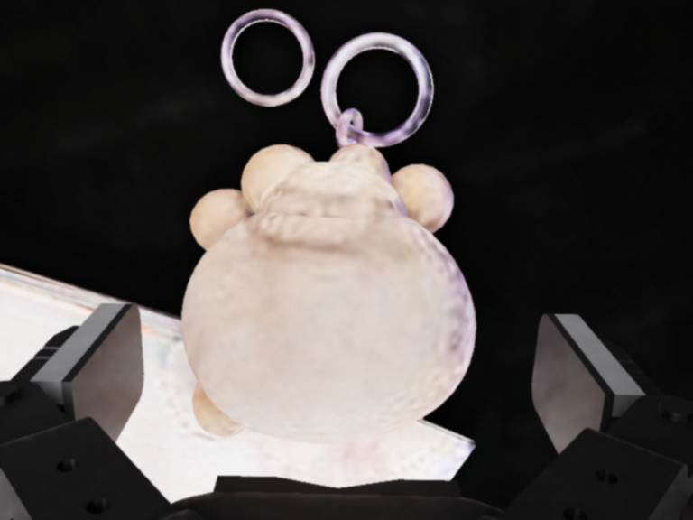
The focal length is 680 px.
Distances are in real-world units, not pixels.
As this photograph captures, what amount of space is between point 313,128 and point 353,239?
46 mm

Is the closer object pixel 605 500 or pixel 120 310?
pixel 605 500

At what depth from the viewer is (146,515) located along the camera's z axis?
7.0cm

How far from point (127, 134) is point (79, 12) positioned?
0.03 meters

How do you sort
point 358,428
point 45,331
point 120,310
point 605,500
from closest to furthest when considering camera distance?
point 605,500 < point 120,310 < point 358,428 < point 45,331

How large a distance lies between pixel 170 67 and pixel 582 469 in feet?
0.46

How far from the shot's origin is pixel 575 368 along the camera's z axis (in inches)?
4.85

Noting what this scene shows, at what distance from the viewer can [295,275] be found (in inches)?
5.60

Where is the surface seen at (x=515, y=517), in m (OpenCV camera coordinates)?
(0.018, 0.027, 0.071)

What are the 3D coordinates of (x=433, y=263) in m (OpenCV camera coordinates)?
(0.019, 0.001, 0.152)

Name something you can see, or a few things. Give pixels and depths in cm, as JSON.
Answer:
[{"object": "beige plush keychain", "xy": [294, 307], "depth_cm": 14.2}]

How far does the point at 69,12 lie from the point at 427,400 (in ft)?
0.42

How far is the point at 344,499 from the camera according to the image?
0.08m

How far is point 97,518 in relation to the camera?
69mm

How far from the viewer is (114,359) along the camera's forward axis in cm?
12.9

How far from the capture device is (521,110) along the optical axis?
17.7 cm

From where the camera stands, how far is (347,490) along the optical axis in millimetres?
86

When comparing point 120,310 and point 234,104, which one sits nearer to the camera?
point 120,310
